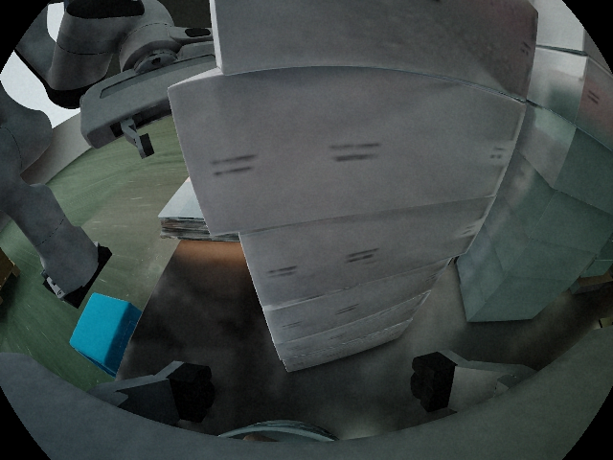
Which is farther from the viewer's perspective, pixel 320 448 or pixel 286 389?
pixel 286 389

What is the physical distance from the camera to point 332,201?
10.1 centimetres

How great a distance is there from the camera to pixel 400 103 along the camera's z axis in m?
0.075

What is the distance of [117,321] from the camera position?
60.2cm

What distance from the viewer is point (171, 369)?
0.211 feet

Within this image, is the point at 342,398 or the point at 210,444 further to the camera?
the point at 342,398

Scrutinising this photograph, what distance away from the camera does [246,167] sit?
8.2 centimetres

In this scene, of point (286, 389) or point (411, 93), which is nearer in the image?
point (411, 93)

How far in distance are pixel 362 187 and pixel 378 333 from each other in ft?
0.753

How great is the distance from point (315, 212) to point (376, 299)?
120 mm

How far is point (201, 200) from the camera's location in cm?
8.7

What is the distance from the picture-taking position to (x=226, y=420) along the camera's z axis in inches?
8.96

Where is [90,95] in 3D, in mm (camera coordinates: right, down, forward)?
(-233, -145, 149)

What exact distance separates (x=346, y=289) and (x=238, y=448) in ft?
0.451

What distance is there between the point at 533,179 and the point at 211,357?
1.565 feet

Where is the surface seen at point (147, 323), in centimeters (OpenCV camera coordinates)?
(-27.8, 16.4, 32.8)

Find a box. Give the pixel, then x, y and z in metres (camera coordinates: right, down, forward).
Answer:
(299, 314), at (-0.005, 0.061, 0.162)

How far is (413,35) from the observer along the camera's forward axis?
0.173 ft
